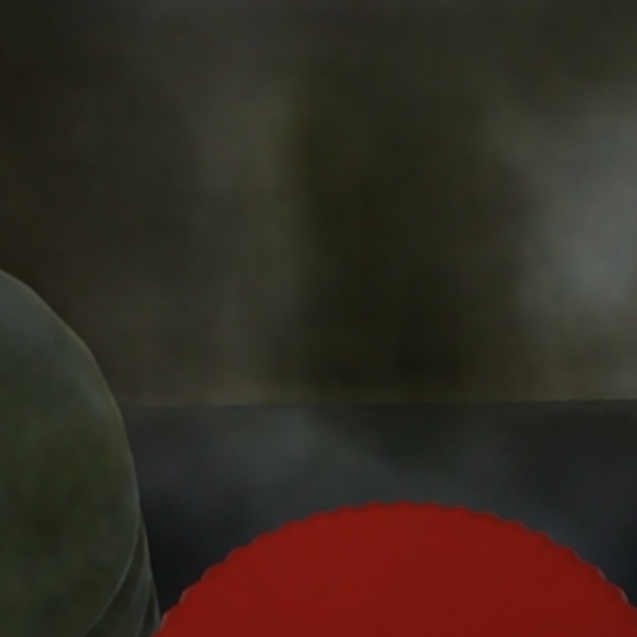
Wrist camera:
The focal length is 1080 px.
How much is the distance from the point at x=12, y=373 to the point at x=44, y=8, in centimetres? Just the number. 27.9
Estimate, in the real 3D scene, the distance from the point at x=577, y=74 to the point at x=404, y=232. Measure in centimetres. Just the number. 9.3
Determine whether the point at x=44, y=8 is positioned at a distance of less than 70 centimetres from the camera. yes
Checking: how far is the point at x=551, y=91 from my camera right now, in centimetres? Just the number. 40.5
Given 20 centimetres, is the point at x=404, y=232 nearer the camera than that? no
